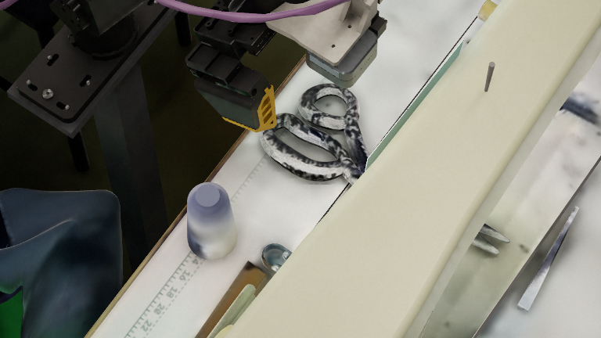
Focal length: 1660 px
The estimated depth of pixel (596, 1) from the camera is 1.4 m.
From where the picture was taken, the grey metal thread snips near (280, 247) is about 1.6 m away.
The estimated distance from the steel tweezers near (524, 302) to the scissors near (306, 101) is 0.3 m.
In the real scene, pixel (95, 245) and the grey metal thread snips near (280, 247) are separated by 0.2 m, point to point.
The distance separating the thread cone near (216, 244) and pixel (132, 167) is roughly 0.4 m.
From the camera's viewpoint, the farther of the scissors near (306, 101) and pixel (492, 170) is the scissors near (306, 101).
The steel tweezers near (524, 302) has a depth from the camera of 1.5 m.
